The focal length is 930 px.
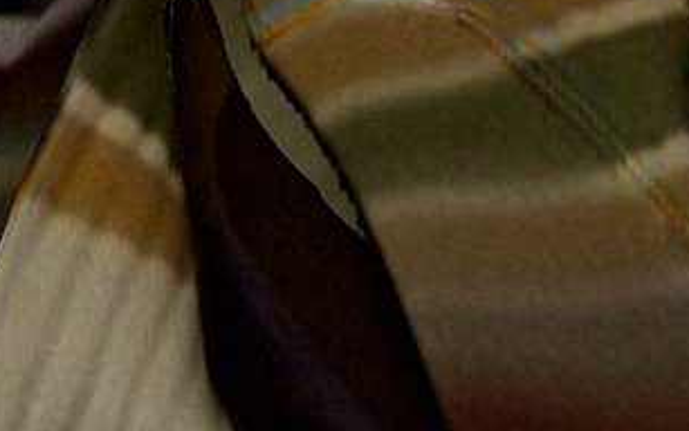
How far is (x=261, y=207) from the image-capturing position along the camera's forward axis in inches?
7.62

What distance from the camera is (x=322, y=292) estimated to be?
191 mm

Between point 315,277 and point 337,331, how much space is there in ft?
0.039

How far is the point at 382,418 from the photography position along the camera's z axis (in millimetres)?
186

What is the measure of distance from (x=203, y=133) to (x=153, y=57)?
24mm

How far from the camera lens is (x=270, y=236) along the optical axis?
19.2 cm

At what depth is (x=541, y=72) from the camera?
19.6 centimetres

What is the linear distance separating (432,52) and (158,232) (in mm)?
68

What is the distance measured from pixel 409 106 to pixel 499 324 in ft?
0.156

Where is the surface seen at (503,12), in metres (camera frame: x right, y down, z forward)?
(0.032, -0.041, 0.200)

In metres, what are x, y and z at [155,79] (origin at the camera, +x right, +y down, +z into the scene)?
(-0.036, -0.026, 0.176)

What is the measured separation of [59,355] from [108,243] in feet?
0.075

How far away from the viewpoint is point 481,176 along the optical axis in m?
0.192

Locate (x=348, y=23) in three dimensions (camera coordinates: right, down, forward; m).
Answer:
(0.000, -0.040, 0.200)

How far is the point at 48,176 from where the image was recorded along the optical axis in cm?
16.4

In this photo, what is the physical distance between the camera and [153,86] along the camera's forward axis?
0.176 metres

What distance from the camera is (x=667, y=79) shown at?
7.73 inches
